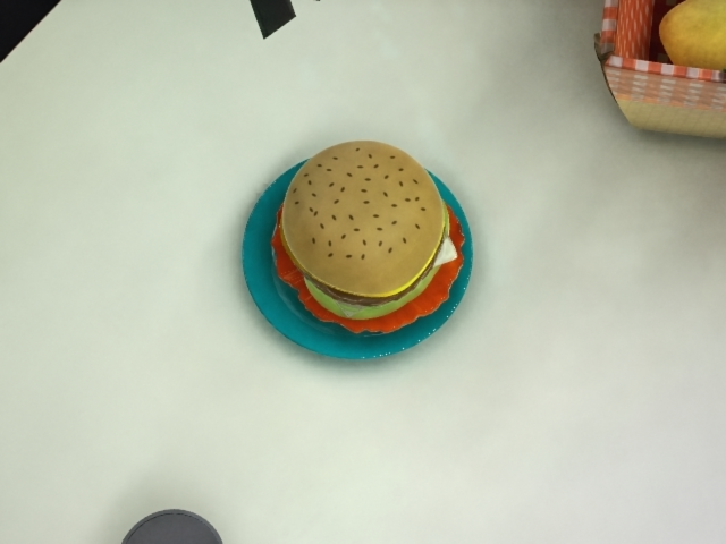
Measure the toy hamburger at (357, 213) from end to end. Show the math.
Actual size ≈ 6.5 cm
Endpoints: (291, 180), (434, 251)
Apparent size = √((434 − 291)² + (251 − 180)²) = 160 px
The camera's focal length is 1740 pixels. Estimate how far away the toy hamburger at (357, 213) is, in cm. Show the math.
Distance from the camera = focal length × actual size ÷ apparent size = 1740 × 6.5 ÷ 160 = 70.7 cm
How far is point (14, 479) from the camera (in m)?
0.733
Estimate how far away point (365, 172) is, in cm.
69.9
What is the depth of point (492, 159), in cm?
77.6
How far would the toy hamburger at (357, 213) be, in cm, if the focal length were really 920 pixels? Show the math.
Distance from the camera = focal length × actual size ÷ apparent size = 920 × 6.5 ÷ 160 = 37.4 cm
